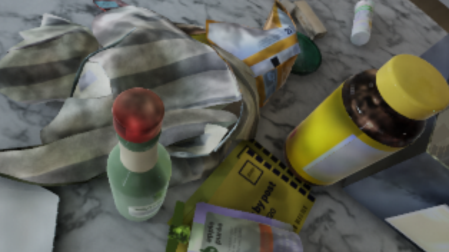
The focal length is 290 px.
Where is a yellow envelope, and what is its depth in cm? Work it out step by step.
Location: (269, 191)
Opposite edges: (227, 175), (301, 228)
Size in pixels = sqrt((301 - 227)**2 + (228 - 175)**2) = 91 px
Actual size ~ 10.4 cm
Depth = focal length * actual size / size in pixels = 290 * 10.4 / 91 = 33.1 cm
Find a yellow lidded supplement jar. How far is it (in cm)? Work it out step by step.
Location: (321, 142)
Opposite edges: (319, 104), (374, 162)
Size in pixels = sqrt((374 - 319)**2 + (162 - 104)**2) = 80 px
Actual size ~ 7.7 cm
Depth = focal length * actual size / size in pixels = 290 * 7.7 / 80 = 27.9 cm
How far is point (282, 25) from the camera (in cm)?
34.7
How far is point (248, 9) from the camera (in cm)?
47.2
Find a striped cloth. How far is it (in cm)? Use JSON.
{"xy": [42, 63], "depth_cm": 30.3}
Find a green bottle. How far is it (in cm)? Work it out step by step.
Location: (149, 171)
Opposite edges: (108, 178), (171, 174)
Size in pixels = sqrt((171 - 108)**2 + (178 - 174)**2) = 63 px
Actual size ~ 4.4 cm
Depth = focal length * actual size / size in pixels = 290 * 4.4 / 63 = 20.3 cm
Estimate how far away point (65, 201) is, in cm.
28.5
